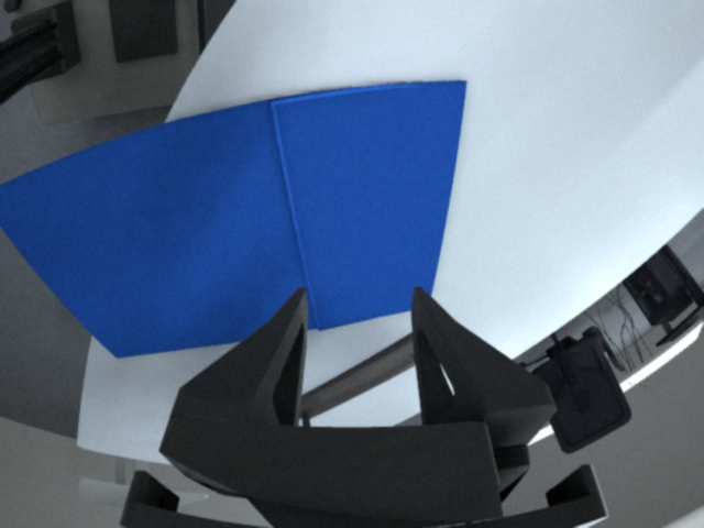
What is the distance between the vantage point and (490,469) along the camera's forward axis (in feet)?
0.191

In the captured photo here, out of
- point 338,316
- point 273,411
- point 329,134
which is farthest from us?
point 338,316

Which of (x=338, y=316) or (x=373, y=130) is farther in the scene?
(x=338, y=316)

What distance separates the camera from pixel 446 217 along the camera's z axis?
350mm

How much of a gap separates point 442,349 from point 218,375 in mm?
62

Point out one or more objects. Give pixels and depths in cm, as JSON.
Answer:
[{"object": "dark wooden towel rack", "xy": [358, 385], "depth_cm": 60.3}, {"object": "blue towel", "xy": [355, 188], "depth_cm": 30.2}, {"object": "swivel chair", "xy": [583, 392], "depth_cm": 156.1}]

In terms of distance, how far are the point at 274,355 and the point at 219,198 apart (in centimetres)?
22.4

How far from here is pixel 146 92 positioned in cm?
66.8

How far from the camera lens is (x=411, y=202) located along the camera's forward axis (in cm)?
32.7

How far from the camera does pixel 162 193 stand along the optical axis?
10.35 inches

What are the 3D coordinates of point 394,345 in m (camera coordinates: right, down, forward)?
(0.064, 0.124, 0.531)

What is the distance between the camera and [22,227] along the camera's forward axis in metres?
0.242

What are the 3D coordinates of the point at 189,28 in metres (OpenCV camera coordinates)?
(-0.349, -0.508, 0.599)

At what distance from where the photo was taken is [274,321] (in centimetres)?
11.0

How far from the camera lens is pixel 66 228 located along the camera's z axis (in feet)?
0.851

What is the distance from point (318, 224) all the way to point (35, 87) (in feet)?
2.828

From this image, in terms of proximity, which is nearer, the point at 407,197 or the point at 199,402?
the point at 199,402

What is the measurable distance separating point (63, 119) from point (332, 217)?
837 mm
